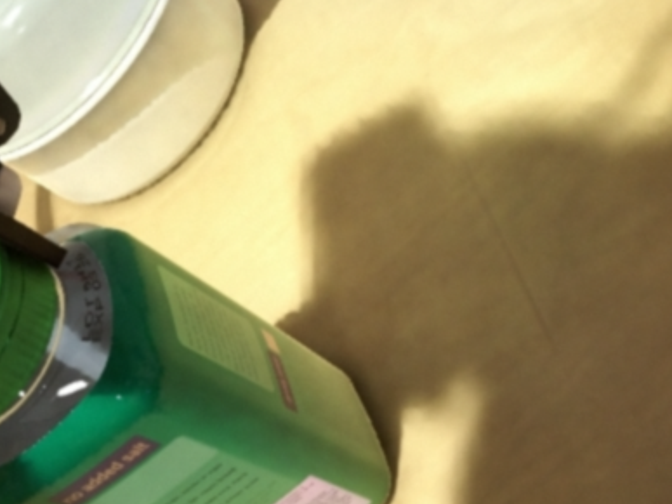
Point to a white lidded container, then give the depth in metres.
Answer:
(148,98), 0.491 metres

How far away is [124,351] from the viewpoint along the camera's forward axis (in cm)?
24.6

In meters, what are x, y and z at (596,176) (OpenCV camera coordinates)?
(0.117, -0.034, 0.374)

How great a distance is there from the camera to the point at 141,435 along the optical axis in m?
0.254

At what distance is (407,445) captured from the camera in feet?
1.206

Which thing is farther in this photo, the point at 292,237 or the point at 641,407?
the point at 292,237

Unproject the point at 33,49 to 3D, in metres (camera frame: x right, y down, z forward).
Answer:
(-0.159, -0.106, 0.444)

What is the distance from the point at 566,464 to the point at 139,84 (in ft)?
1.027

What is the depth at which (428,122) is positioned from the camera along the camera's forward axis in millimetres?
439

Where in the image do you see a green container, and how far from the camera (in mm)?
(188, 463), 274 mm

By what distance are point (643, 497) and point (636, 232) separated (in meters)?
0.110

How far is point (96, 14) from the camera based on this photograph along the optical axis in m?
0.450

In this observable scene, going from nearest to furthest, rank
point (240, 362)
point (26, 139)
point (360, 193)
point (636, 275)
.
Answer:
point (240, 362) → point (636, 275) → point (360, 193) → point (26, 139)

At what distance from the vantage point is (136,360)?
246 mm

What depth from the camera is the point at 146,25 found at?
46.4cm

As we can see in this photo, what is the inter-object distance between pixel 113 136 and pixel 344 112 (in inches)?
5.43

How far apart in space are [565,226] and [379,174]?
11.0cm

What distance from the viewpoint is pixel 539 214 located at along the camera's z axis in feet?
1.251

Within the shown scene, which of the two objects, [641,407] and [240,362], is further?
[641,407]
